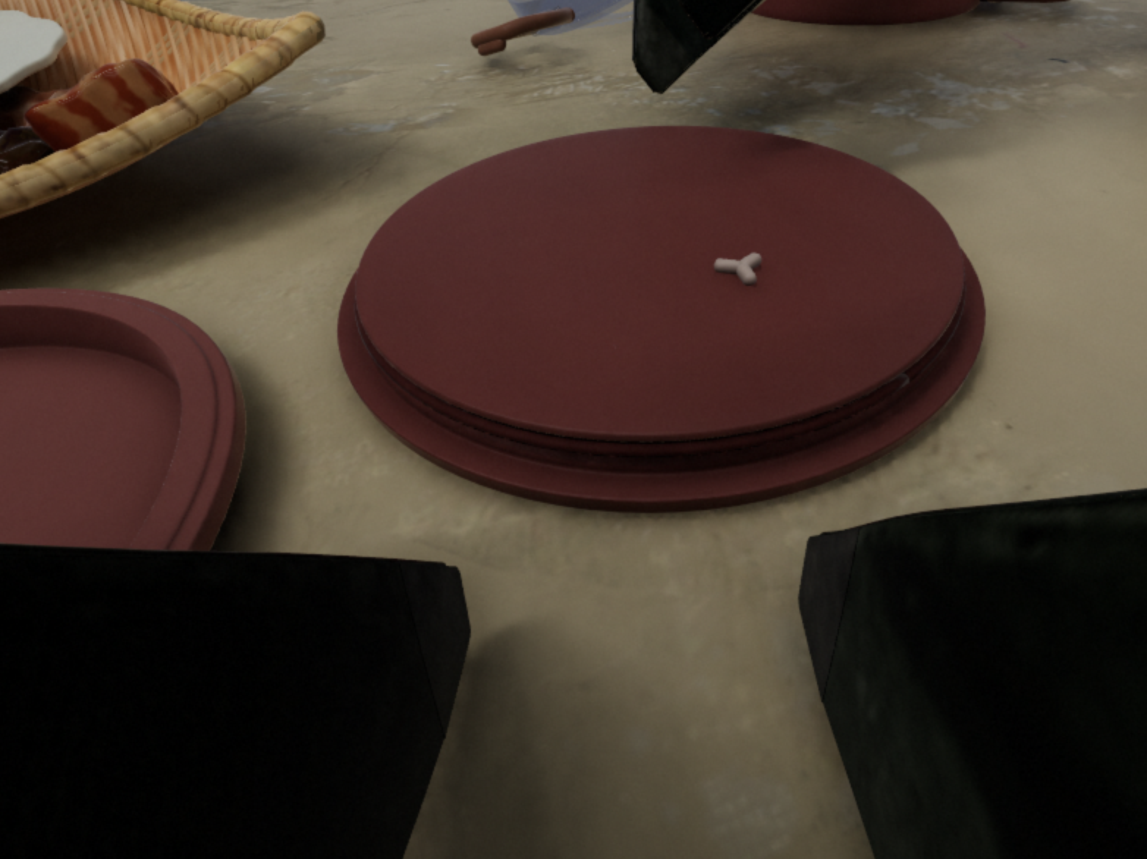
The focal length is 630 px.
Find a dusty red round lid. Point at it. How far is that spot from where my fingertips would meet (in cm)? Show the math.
Where the fingertips would meet: pixel (638, 539), depth ≈ 7.7 cm
Dusty red round lid: pixel (735, 348), depth ≈ 11.0 cm
Forward = object depth - fingertip depth = 11.0 - 7.7 = 3.3 cm
Right of the fingertips ≈ 1.6 cm
Down from the fingertips ≈ -2.5 cm
Distance = √(forward² + right² + down²) = √(3.3² + 1.6² + (-2.5)²) = 4.4 cm
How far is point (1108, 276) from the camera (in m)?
0.144
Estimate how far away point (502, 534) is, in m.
0.097
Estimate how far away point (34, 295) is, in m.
0.131
